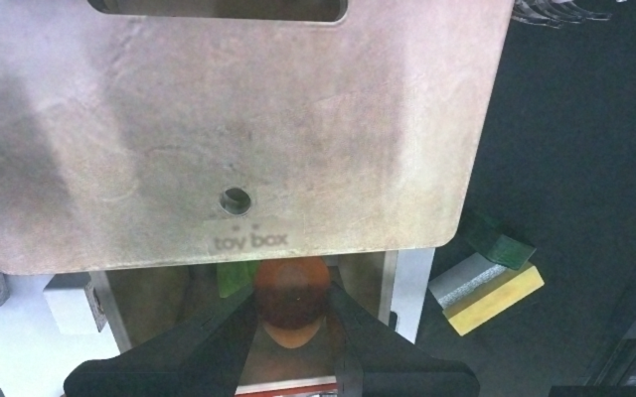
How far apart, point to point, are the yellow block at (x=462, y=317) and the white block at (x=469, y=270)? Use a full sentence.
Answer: The 3D distance between the yellow block at (x=462, y=317) and the white block at (x=469, y=270) comes to 36 millimetres.
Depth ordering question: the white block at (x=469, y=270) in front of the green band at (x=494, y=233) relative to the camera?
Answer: No
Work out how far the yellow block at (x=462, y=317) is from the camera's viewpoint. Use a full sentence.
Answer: The yellow block at (x=462, y=317) has a depth from the camera of 249 millimetres.
